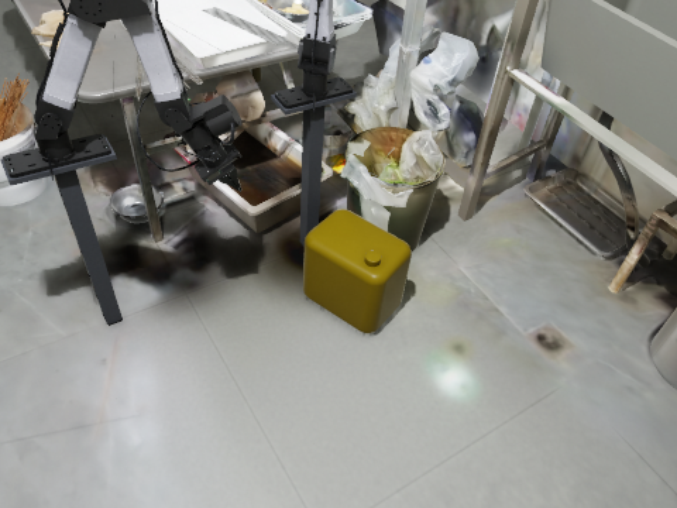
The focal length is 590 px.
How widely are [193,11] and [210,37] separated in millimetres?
165

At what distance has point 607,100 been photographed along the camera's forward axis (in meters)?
1.48

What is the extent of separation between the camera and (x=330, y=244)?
160.9 cm

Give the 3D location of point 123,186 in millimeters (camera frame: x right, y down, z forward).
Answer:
(-702, -220, 2002)

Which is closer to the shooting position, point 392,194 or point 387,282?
point 387,282

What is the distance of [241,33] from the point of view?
175.6 centimetres

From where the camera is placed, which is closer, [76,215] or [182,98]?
[182,98]

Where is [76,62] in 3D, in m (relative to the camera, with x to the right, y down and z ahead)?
(-0.483, -0.355, 1.139)

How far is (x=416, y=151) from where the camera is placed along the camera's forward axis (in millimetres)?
1847

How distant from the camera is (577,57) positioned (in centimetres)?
150.0

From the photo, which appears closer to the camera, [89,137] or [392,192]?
[89,137]

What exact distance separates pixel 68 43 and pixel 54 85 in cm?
9.5

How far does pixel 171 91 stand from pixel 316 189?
25.22 inches

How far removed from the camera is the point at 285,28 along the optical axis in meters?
1.69

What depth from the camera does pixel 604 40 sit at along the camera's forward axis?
1406mm

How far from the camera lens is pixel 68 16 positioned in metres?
1.07

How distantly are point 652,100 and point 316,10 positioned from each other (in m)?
0.82

